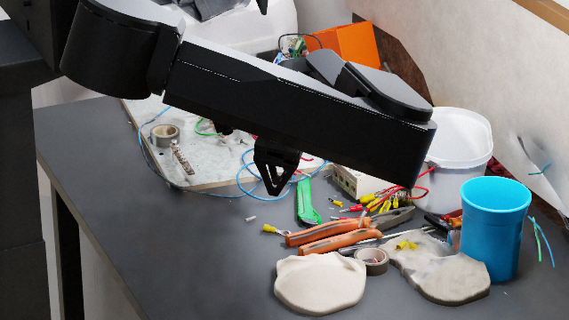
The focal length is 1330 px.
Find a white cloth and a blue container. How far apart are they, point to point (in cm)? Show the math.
White cloth: pixel (316, 282), depth ≈ 190.2 cm
Blue container: pixel (495, 245), depth ≈ 192.5 cm
Difference in the image plane ≈ 26.5 cm
Depth difference = 192.5 − 190.2 = 2.3 cm
Straight-line distance = √(difference in the image plane² + depth difference²) = √(26.5² + 2.3²) = 26.6 cm
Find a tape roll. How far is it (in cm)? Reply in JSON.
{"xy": [370, 269], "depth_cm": 196.3}
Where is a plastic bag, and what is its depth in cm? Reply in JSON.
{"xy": [416, 249], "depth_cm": 199.4}
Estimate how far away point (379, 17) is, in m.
2.479
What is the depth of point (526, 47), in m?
2.062
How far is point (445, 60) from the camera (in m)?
2.291
